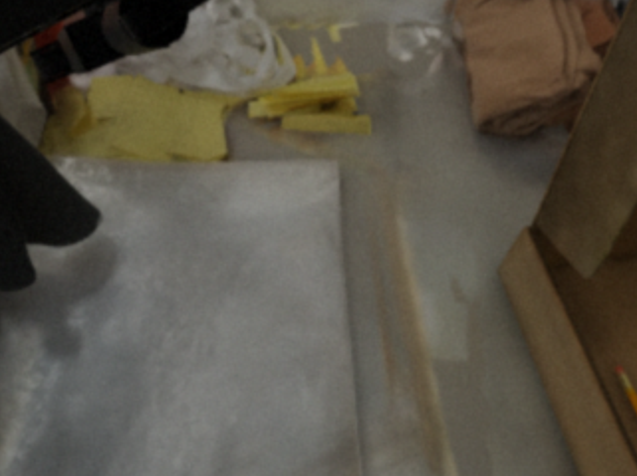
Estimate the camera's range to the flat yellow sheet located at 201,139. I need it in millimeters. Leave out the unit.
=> 653
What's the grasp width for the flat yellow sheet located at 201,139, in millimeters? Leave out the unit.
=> 73
